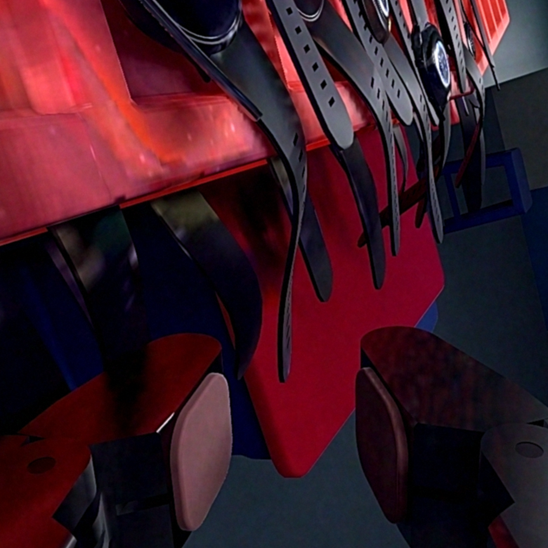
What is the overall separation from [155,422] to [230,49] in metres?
0.089

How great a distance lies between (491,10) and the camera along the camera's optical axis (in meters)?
0.800

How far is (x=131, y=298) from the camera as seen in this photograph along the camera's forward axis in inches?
6.66

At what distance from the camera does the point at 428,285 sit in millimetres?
898

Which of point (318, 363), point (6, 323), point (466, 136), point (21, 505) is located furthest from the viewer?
point (318, 363)

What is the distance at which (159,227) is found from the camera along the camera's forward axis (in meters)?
0.537

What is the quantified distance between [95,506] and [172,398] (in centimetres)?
2.7

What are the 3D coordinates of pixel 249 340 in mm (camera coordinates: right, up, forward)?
(-9, -25, 245)

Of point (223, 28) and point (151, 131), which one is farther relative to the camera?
point (223, 28)

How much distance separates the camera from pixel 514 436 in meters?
0.119

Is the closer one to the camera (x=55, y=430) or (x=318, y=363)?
(x=55, y=430)

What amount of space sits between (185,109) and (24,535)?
87mm

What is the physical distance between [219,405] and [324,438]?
449 millimetres

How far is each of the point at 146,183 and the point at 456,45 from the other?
0.934ft

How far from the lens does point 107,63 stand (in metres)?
0.120

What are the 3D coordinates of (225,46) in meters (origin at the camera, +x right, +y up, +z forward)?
(-0.012, 0.054, 0.151)

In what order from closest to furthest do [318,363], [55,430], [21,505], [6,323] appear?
[21,505] → [55,430] → [6,323] → [318,363]

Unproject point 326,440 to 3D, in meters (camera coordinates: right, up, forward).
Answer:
(0.049, -0.153, 0.588)

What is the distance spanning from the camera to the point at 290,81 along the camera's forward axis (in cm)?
20.3

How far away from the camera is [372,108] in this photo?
22.3 centimetres

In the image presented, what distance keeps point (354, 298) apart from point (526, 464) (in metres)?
0.578

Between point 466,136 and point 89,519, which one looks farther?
point 466,136

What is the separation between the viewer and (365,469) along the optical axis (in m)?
0.160
